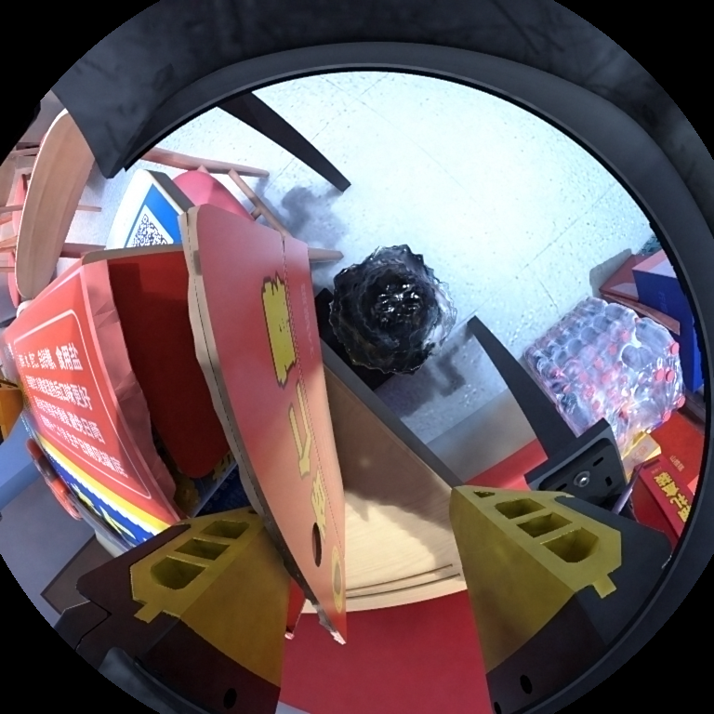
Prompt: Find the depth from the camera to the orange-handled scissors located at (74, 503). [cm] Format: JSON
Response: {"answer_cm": 11.4}

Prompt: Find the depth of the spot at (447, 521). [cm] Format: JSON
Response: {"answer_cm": 22.2}

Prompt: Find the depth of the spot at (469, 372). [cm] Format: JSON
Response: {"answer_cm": 92.1}

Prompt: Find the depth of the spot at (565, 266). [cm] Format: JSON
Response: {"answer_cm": 72.0}

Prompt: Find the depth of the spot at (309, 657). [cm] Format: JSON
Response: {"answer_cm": 74.4}

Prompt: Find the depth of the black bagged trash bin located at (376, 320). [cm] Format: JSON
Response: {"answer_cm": 87.4}

